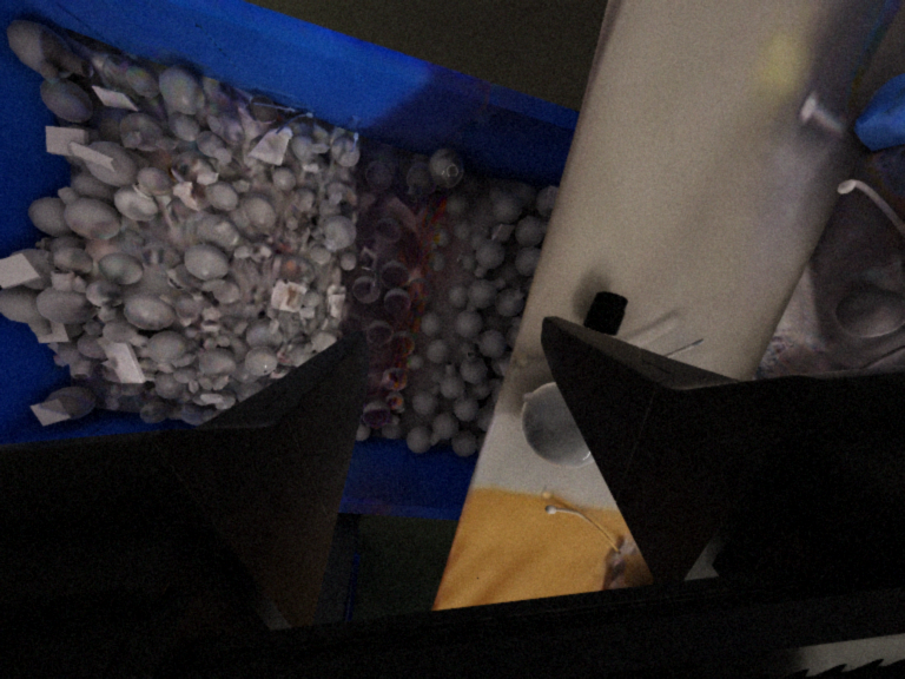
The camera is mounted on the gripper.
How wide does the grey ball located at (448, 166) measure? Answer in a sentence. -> It measures about 37 millimeters.
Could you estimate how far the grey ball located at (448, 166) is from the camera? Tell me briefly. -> 334 millimeters.
